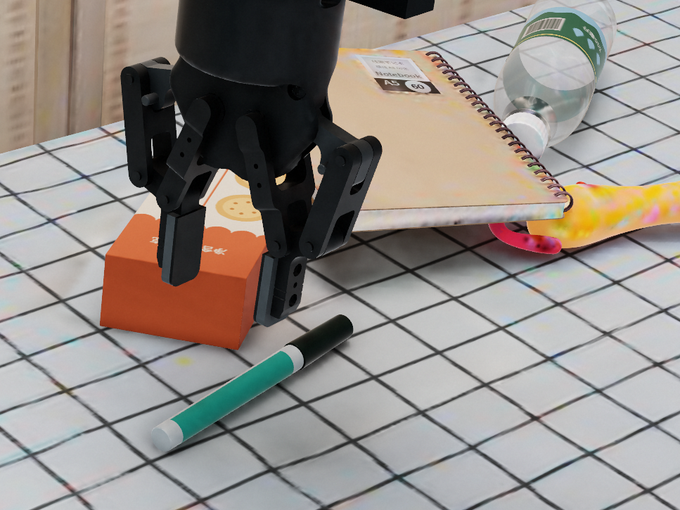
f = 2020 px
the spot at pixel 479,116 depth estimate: 49 inches
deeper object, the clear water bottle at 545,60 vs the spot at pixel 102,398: the clear water bottle at 545,60
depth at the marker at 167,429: 39 inches
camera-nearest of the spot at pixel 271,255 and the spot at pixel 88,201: the spot at pixel 271,255
